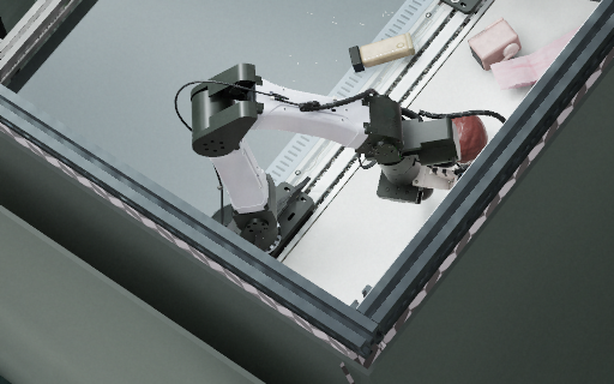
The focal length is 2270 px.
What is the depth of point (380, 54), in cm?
371.5
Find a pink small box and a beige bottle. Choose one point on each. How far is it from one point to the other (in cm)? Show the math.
Pink small box: pixel (489, 42), depth ≈ 365.6 cm
Beige bottle: pixel (399, 48), depth ≈ 371.1 cm
Offset in the image plane ≈ 14.3 cm
Depth offset = 371.1 − 365.6 = 5.5 cm
Total distance = √(offset in the image plane² + depth offset²) = √(14.3² + 5.5²) = 15.3 cm
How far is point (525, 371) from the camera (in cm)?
249.9
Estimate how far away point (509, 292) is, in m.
2.358
